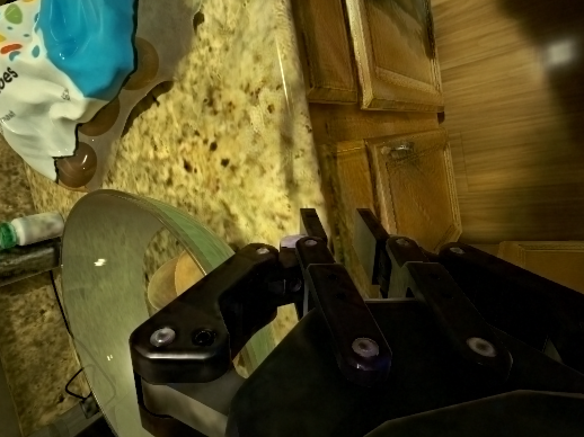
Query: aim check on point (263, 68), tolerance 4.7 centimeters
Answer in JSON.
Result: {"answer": false}
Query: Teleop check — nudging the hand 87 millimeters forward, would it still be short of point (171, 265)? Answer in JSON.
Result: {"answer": true}
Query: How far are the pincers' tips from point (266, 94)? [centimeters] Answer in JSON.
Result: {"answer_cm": 16.1}
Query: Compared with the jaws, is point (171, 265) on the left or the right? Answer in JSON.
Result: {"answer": "left"}
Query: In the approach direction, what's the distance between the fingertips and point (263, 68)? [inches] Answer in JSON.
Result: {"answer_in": 5.9}
